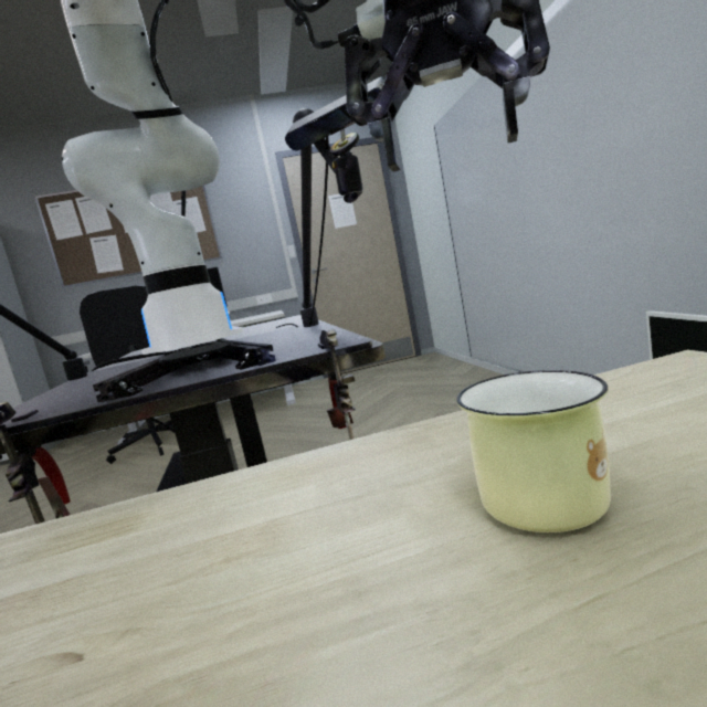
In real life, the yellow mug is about 120 mm long.
